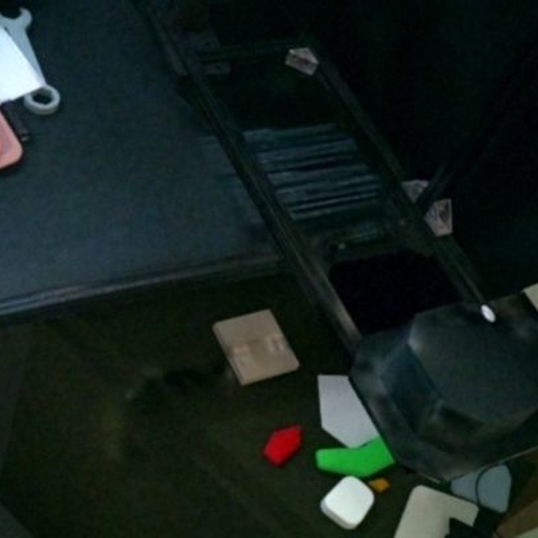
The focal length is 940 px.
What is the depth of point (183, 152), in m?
1.007
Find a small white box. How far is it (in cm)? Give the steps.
Location: (355, 495)
Edge pixels: (332, 520), (367, 485)
Span in pixels = √((367 - 332)² + (520 - 485)²) = 49 px
Actual span ≈ 5.4 cm
Distance = focal length · actual span / span in pixels = 940 · 5.4 / 49 = 103.6 cm
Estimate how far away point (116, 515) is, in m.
1.225
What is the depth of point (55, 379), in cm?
113.2
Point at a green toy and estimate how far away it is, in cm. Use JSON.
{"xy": [327, 460], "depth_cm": 98.9}
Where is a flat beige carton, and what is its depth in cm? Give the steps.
Location: (249, 346)
Edge pixels: (241, 316), (271, 376)
Span in pixels = √((271 - 241)² + (376 - 316)²) = 67 px
Actual span ≈ 8.0 cm
Distance = focal length · actual span / span in pixels = 940 · 8.0 / 67 = 112.2 cm
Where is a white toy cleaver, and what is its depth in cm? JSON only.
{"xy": [12, 80], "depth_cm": 99.8}
